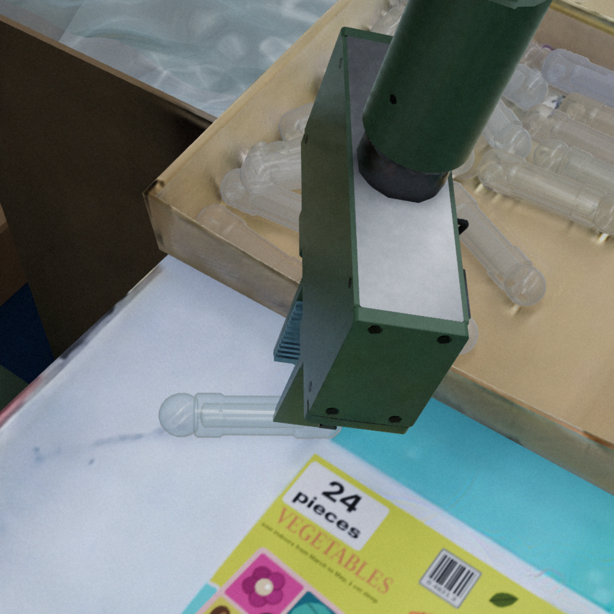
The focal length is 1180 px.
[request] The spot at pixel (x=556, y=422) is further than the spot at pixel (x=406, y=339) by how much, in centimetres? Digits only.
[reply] 14.9
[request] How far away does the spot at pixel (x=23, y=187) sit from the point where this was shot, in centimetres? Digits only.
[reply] 115.3
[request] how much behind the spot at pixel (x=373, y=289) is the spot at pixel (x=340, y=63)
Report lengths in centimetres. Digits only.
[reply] 7.3
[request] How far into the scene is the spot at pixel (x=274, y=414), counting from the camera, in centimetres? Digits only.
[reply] 56.5
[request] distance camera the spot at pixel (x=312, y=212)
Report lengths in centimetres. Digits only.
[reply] 50.1
